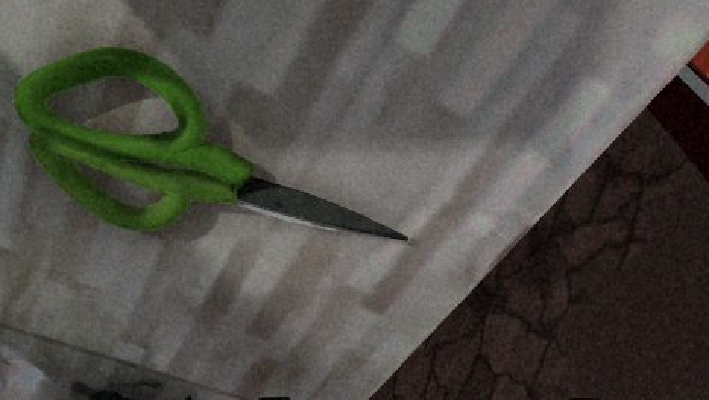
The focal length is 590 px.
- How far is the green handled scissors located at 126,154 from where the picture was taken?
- 7.9 inches
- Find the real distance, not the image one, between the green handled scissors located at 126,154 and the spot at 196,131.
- 1.0 inches
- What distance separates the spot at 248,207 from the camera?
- 8.7 inches
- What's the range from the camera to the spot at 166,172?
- 8.2 inches
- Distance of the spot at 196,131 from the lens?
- 7.7 inches
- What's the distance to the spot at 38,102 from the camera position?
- 7.6 inches
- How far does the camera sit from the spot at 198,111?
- 7.6 inches
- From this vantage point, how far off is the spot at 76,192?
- 8.4 inches
